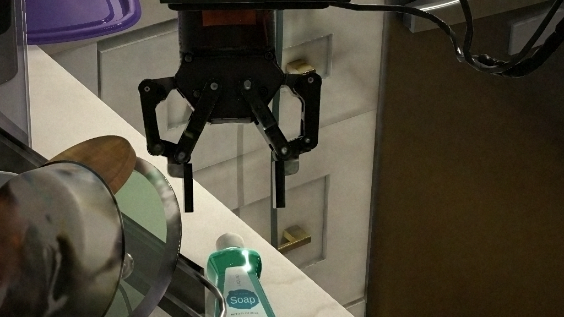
From the camera's point of view, how much farther is point (x=429, y=124) than point (x=224, y=91)?
A: 11.1 ft B: 2.7 ft C: 4.4 ft D: 7.0 ft
B

In three-dimensional space, how far apart are point (x=480, y=99) and point (x=326, y=23)?
A: 1.9 ft B: 1.0 ft C: 3.8 ft
B

Could you estimate how far point (x=480, y=99) is from the camera?
A: 12.9 ft B: 7.4 ft C: 22.5 ft D: 39.2 ft
B

Any idea how far point (x=106, y=309) is from point (x=224, y=91)?
A: 1.4 ft B: 0.8 ft
B

Guess how far point (x=538, y=188) is from the lens.
A: 7.9 ft B: 3.8 ft C: 5.5 ft D: 11.4 ft
A

How far apart are point (x=351, y=50) and point (x=538, y=188) in real space, point to point?
A: 2.3 ft B: 1.5 ft
B

Point (x=326, y=23) and point (x=106, y=309): which is further from the camera?
A: point (x=106, y=309) B: point (x=326, y=23)
B

